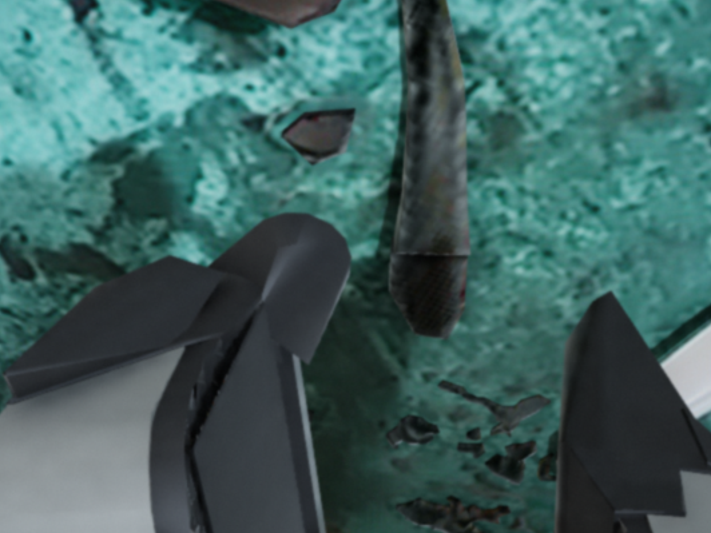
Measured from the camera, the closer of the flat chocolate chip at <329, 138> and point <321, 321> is point <321, 321>.
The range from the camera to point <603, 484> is 4.0 inches.
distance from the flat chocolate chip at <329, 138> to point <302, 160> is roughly 0.3 inches
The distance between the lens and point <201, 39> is 5.7 inches.
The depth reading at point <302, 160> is 6.1 inches.
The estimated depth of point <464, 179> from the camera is 6.0 inches.
